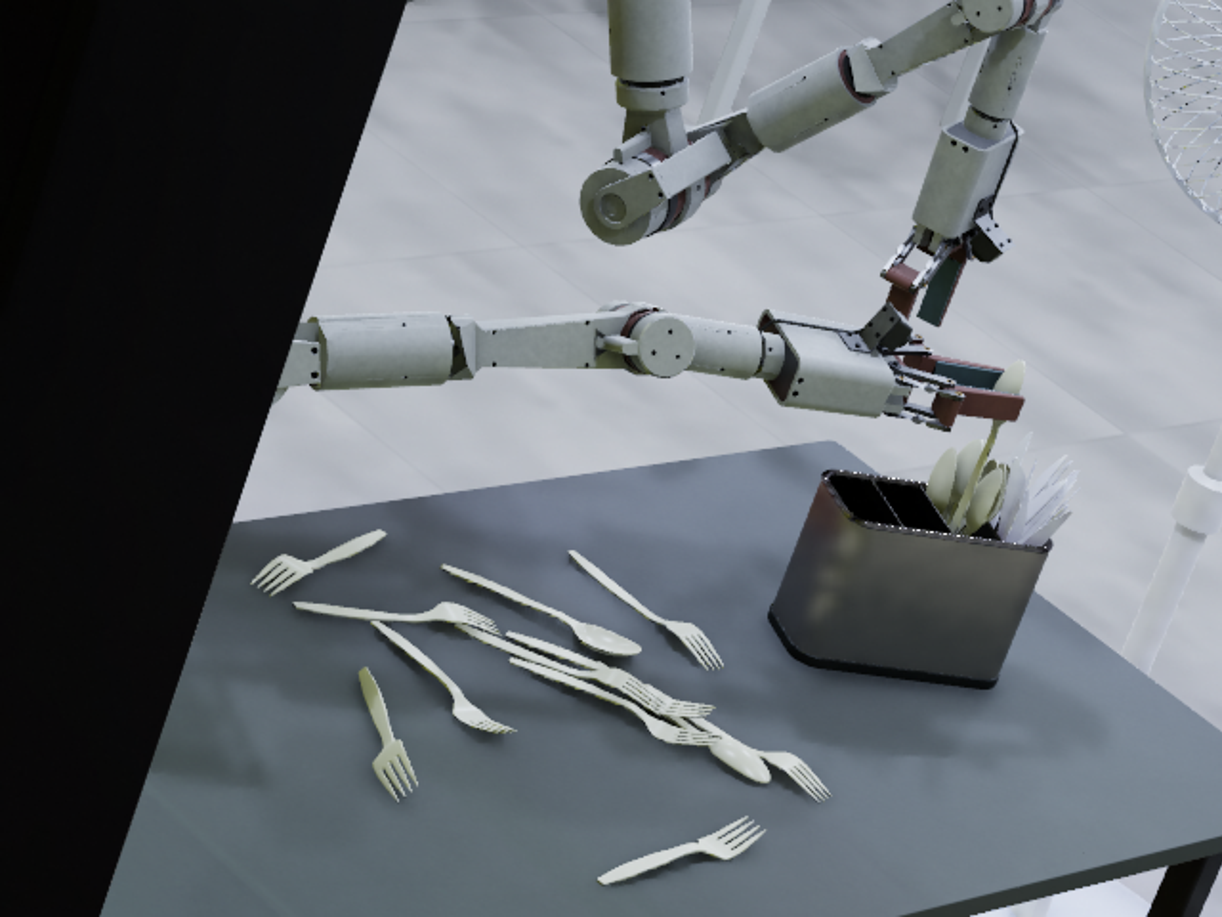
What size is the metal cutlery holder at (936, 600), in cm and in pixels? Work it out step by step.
True size: about 18.7 cm
Edge pixels: (796, 546), (1015, 632)
Apparent size = sqrt((1015 - 796)^2 + (632 - 546)^2) = 235 px
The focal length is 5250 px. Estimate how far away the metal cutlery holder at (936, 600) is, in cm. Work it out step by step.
Depth = focal length * true size / apparent size = 5250 * 18.7 / 235 = 417.8 cm
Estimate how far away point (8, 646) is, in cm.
293.6
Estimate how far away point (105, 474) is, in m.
2.92
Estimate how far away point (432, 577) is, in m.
3.97
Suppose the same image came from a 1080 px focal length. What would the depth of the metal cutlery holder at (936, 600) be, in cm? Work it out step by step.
Depth = focal length * true size / apparent size = 1080 * 18.7 / 235 = 85.9 cm
